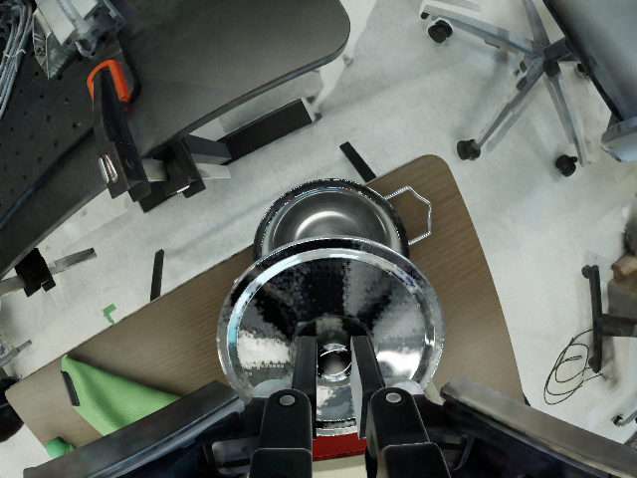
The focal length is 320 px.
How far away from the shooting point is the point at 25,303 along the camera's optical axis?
1013 mm

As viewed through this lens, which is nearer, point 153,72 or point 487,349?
point 153,72

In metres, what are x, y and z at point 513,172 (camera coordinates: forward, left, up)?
(0.912, -0.634, 0.216)

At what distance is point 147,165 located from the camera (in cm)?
21.3

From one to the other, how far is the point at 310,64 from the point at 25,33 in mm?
271

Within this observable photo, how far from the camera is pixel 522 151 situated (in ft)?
2.949

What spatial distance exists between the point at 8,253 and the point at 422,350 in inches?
14.81

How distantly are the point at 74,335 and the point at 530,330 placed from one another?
1808 mm

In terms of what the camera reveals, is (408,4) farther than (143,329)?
Yes

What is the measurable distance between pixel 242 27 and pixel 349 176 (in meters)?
0.745

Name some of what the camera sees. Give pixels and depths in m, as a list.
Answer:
- grey office chair (612, 55): 0.355 m

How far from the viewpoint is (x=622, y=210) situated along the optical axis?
0.927 meters

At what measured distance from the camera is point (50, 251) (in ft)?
3.177

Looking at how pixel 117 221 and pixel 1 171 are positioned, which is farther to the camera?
pixel 117 221

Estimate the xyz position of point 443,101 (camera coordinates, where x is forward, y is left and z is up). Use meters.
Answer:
(0.876, -0.380, 0.419)

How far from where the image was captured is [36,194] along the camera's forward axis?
0.699 ft

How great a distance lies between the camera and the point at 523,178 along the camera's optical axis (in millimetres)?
915

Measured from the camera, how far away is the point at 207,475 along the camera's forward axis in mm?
70
